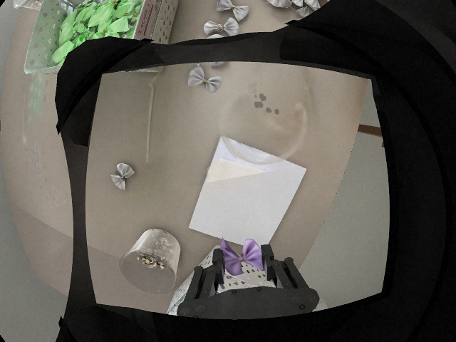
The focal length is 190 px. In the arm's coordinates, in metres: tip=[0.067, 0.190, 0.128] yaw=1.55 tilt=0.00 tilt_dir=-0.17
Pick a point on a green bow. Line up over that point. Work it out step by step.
Green bow: pixel (124, 26)
Going straight down, the gripper lands at: (236, 199)
Error right in the picture ~ -0.113 m
Error up in the picture ~ 0.247 m
Picture right, in the arm's axes = (cos(yaw), sin(yaw)) = (cos(1.55), sin(1.55)) = (0.021, 1.000)
Picture up, in the arm's axes = (-sin(yaw), cos(yaw)) = (-1.000, 0.021)
Move = error right * picture right + error up * picture up = -0.113 * (0.021, 1.000) + 0.247 * (-1.000, 0.021) = (-0.249, -0.108) m
Goal = tip + move = (0.067, 0.190) + (-0.249, -0.108) = (-0.182, 0.082) m
Length of the move = sqrt((-0.249)**2 + (-0.108)**2) = 0.271 m
Already lined up (within 0.02 m)? 0.271 >= 0.02, so no
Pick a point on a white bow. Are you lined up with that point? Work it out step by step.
White bow: pixel (212, 26)
Going straight down, the gripper lands at: (236, 199)
Error right in the picture ~ -0.011 m
Error up in the picture ~ 0.245 m
Picture right, in the arm's axes = (cos(yaw), sin(yaw)) = (cos(1.55), sin(1.55)) = (0.021, 1.000)
Picture up, in the arm's axes = (-sin(yaw), cos(yaw)) = (-1.000, 0.021)
Move = error right * picture right + error up * picture up = -0.011 * (0.021, 1.000) + 0.245 * (-1.000, 0.021) = (-0.245, -0.006) m
Goal = tip + move = (0.067, 0.190) + (-0.245, -0.006) = (-0.178, 0.184) m
Length of the move = sqrt((-0.245)**2 + (-0.006)**2) = 0.245 m
Lined up (within 0.02 m)? 0.245 >= 0.02, so no
